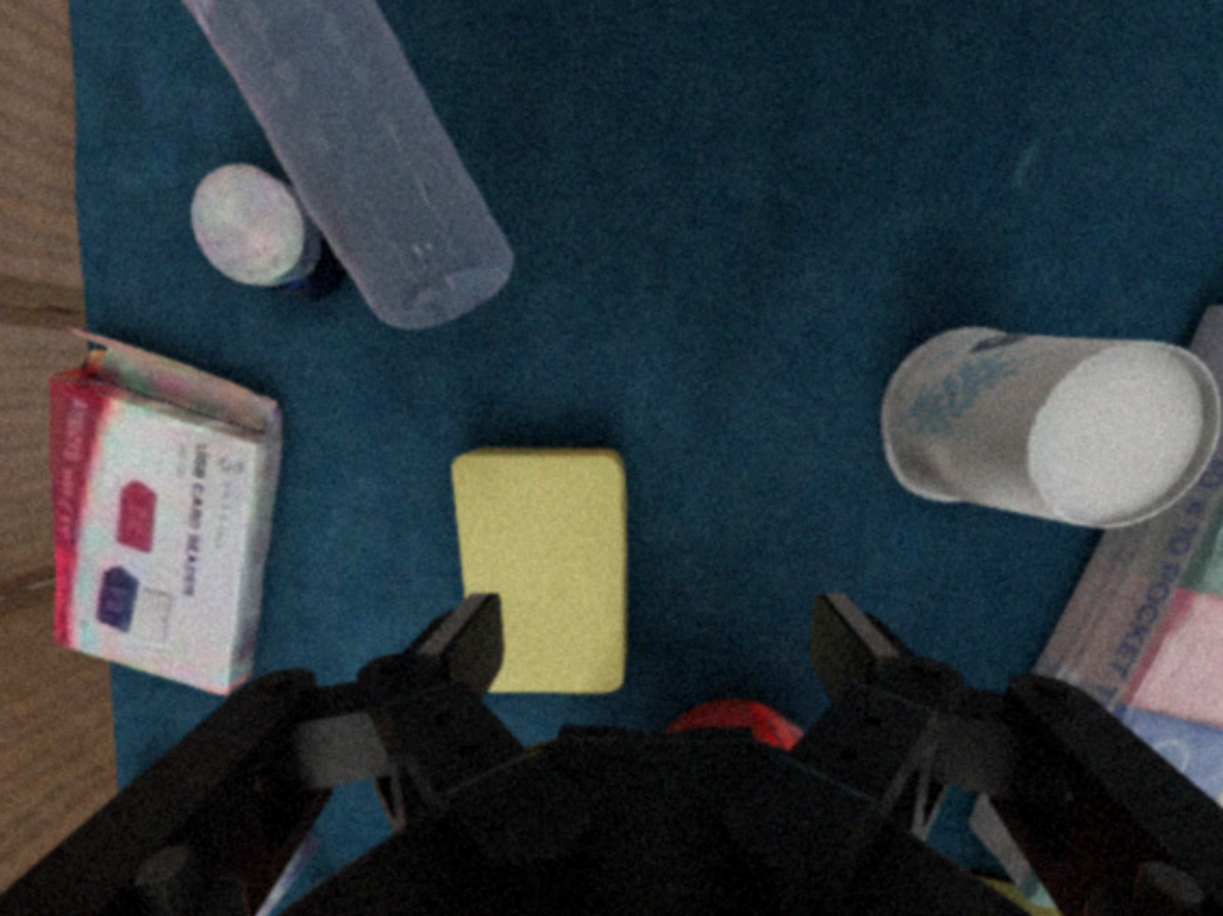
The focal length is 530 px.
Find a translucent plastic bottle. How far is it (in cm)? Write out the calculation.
Location: (415, 259)
Opposite edges: (243, 95), (380, 12)
Span in the image = sqrt((380 - 243)^2 + (95 - 12)^2) = 160 px
True span: about 5.2 cm
Distance = focal length * true span / span in the image = 530 * 5.2 / 160 = 17.2 cm
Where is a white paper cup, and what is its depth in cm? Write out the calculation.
Location: (1049, 424)
Opposite edges: (1042, 517), (1057, 337)
Span in the image = sqrt((1057 - 1042)^2 + (517 - 337)^2) = 181 px
True span: about 5.7 cm
Distance = focal length * true span / span in the image = 530 * 5.7 / 181 = 16.7 cm
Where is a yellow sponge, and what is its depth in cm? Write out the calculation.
Location: (540, 508)
Opposite edges: (539, 447), (539, 692)
Span in the image = 692 - 447 = 245 px
True span: about 11.2 cm
Distance = focal length * true span / span in the image = 530 * 11.2 / 245 = 24.2 cm
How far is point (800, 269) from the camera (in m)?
0.221
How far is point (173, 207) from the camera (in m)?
0.221
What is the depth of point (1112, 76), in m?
0.201
